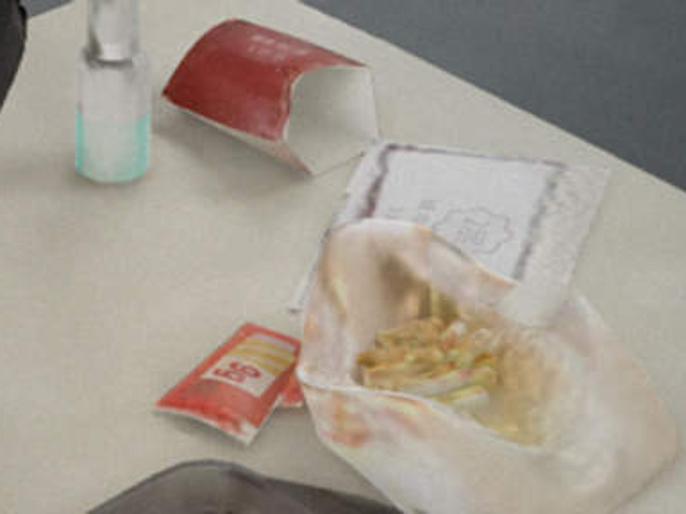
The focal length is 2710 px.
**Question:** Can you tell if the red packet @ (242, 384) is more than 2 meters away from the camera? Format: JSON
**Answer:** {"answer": false}

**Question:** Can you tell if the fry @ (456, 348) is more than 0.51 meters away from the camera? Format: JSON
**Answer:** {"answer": true}

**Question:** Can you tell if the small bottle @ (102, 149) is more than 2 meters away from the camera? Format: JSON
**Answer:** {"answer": false}

